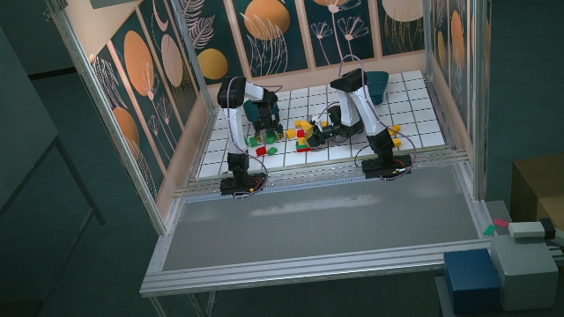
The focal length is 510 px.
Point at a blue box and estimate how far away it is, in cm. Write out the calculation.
Pixel: (482, 294)
Edge pixels: (469, 250), (475, 313)
Span in the image = √((475 − 469)² + (313 − 250)²) = 63 px
Real span ≈ 18.6 cm
Distance = focal length × real span / span in the image = 510 × 18.6 / 63 = 150.6 cm
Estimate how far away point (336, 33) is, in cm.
261.6
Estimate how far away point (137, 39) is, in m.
2.116
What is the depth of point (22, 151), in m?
2.750
